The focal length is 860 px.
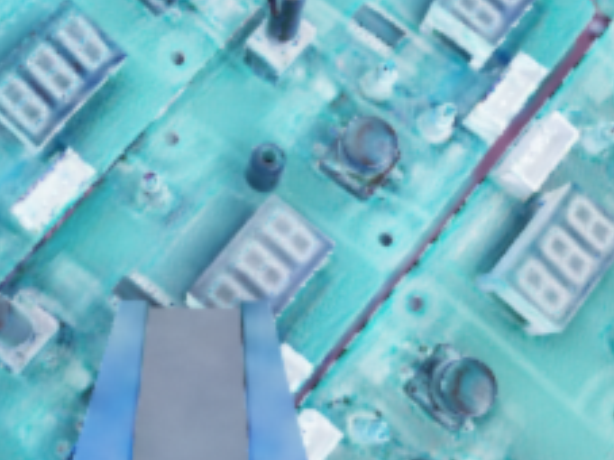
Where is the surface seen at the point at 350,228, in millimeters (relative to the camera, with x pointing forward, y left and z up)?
(157, -7, 0)

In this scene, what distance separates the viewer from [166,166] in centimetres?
15.6

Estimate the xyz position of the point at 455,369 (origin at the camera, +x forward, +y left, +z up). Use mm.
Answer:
(144, -24, -23)

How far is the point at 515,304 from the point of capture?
15.5 centimetres

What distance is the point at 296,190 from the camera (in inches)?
6.22

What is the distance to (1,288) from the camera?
0.489 feet

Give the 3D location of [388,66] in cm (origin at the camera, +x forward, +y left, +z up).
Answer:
(15.7, -1.4, 2.9)

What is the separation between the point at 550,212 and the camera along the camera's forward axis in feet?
0.507

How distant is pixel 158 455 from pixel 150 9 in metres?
0.090

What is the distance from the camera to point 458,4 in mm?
161

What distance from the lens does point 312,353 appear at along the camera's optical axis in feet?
0.493

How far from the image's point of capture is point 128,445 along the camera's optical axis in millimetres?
97

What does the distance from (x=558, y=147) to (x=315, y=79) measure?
4.6 centimetres

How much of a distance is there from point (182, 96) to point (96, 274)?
3.7 cm

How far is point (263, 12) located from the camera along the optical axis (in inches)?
6.58
